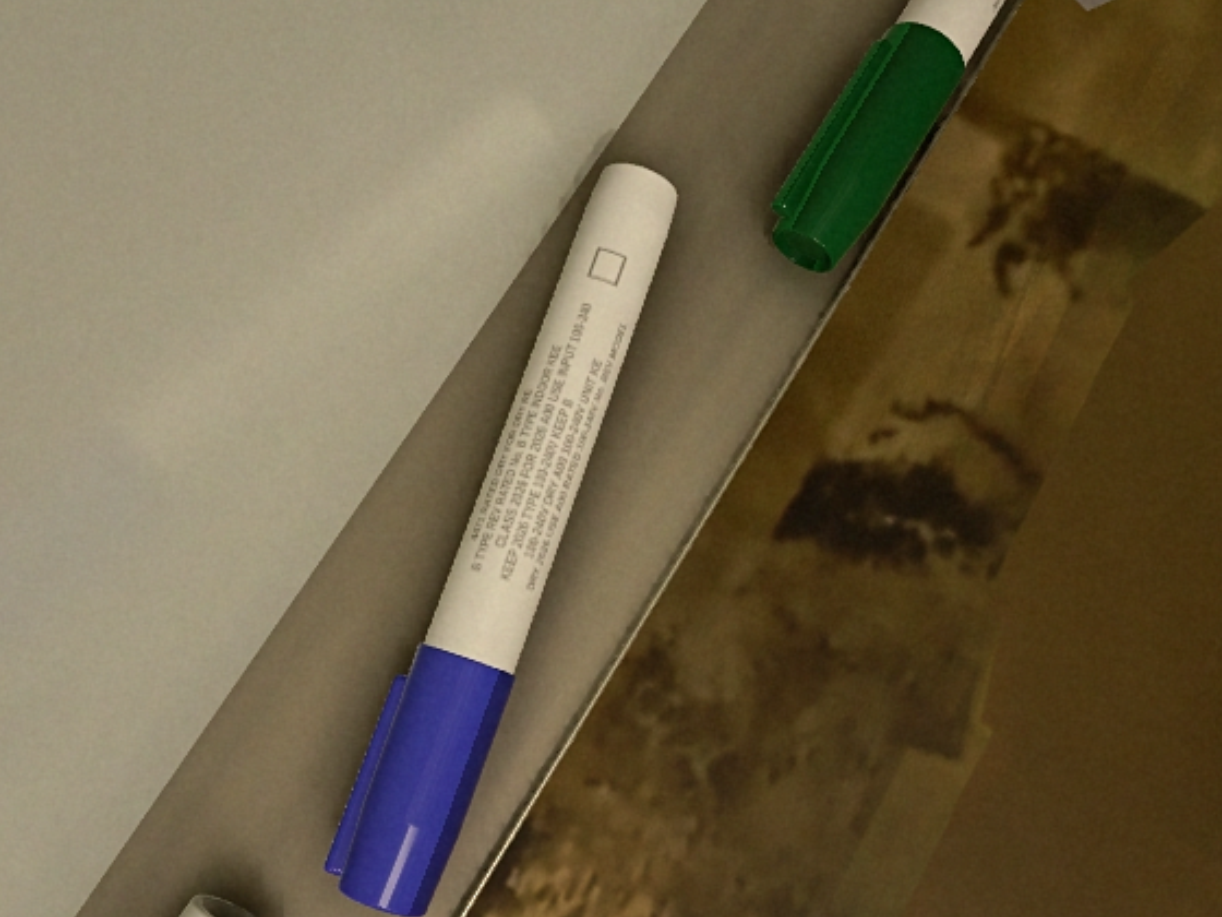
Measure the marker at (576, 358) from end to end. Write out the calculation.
Physical span ≈ 9.4 cm
Opposite edges: (469, 656), (646, 168)
Span in the image = sqrt((646 - 469)^2 + (656 - 168)^2) = 519 px
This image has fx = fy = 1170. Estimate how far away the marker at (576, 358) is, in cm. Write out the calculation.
Depth = focal length * physical span / span in the image = 1170 * 9.4 / 519 = 21.2 cm
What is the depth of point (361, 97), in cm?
13.3
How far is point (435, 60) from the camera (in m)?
0.14
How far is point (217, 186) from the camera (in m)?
0.12
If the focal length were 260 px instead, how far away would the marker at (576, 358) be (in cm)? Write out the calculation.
Depth = focal length * physical span / span in the image = 260 * 9.4 / 519 = 4.7 cm
